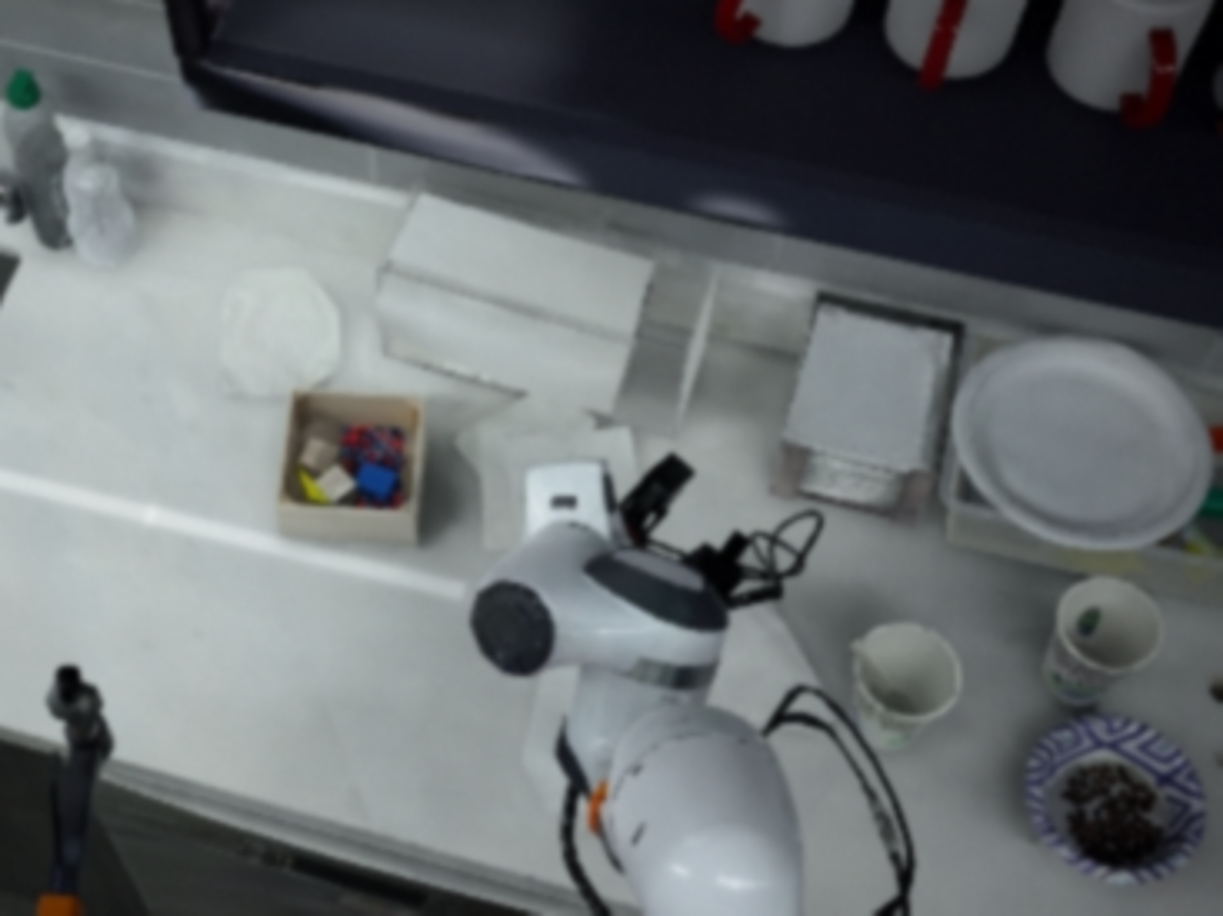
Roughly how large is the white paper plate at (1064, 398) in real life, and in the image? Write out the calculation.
Physical size ~ 22.9 cm
Edges: (953, 441), (1213, 441)
Apparent size = 1213 - 953 = 260 px
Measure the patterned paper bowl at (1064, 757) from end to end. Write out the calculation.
Physical size ~ 15.1 cm
Edges: (1027, 799), (1206, 799)
Apparent size = 1206 - 1027 = 179 px
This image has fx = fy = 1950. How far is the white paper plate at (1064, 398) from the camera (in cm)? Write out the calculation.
Depth = focal length * physical size / apparent size = 1950 * 22.9 / 260 = 171.8 cm
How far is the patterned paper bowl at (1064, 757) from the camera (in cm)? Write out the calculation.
Depth = focal length * physical size / apparent size = 1950 * 15.1 / 179 = 164.5 cm
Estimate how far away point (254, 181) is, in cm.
197.5
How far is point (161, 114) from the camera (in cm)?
195.5
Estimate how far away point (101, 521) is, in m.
1.894
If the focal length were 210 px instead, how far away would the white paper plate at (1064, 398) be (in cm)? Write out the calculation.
Depth = focal length * physical size / apparent size = 210 * 22.9 / 260 = 18.5 cm
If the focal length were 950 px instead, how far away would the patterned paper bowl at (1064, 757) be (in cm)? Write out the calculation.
Depth = focal length * physical size / apparent size = 950 * 15.1 / 179 = 80.1 cm
